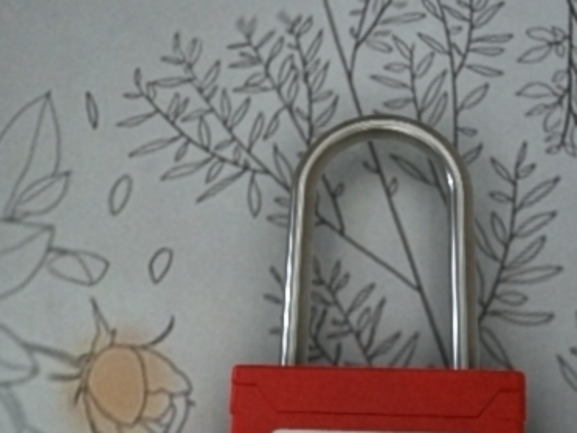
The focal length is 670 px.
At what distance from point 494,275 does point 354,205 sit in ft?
0.087

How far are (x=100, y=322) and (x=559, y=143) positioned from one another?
8.5cm

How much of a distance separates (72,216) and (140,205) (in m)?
0.012

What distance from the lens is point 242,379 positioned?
87 mm

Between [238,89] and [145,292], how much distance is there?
4.2cm

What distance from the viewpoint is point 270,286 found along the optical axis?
113mm

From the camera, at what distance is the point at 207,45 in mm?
133

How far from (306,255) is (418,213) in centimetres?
2.4

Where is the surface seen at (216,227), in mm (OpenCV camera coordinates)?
(-12, 2, 119)

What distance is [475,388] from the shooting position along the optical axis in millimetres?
83

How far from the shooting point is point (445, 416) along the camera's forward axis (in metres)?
0.082

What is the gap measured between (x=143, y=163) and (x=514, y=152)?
66mm

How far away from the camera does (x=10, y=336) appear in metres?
0.116

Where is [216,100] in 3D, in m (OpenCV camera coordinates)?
(-0.013, -0.022, 0.128)

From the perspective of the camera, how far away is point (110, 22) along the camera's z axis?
138 millimetres

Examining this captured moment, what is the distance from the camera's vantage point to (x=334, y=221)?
116mm

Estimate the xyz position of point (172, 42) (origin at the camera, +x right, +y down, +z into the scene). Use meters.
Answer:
(-0.022, -0.033, 0.134)

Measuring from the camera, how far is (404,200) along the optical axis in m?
0.115
